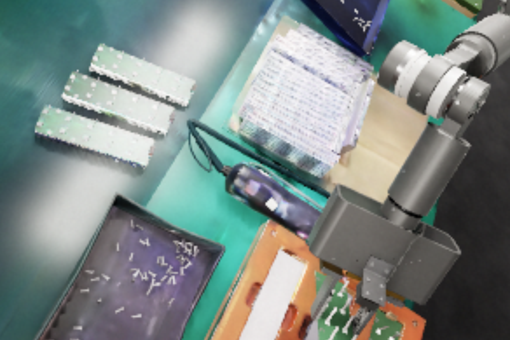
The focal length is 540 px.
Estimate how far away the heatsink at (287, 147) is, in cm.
88.4
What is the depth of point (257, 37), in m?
1.036
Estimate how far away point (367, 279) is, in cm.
57.1
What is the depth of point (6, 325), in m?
0.646
